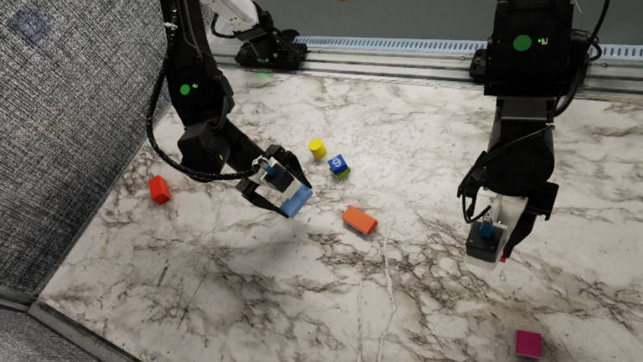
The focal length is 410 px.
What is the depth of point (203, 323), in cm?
74.4
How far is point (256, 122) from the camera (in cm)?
97.6
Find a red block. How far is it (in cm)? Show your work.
Location: (162, 188)
Edges: (155, 176), (162, 204)
Size in pixels = √((162 − 155)² + (204 − 176)²) = 29 px
Real size ≈ 6.8 cm
Distance from the camera = focal length × real size ÷ size in pixels = 410 × 6.8 ÷ 29 = 96.1 cm
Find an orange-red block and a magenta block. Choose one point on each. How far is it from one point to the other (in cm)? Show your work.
Orange-red block: pixel (357, 220), depth ≈ 73.4 cm
Magenta block: pixel (525, 343), depth ≈ 55.5 cm
Gap across the image ≈ 25.8 cm
Depth gap = 73.4 − 55.5 = 17.9 cm
Distance = √(gap across the image² + depth gap²) = √(25.8² + 17.9²) = 31.4 cm
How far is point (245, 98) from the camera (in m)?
1.04
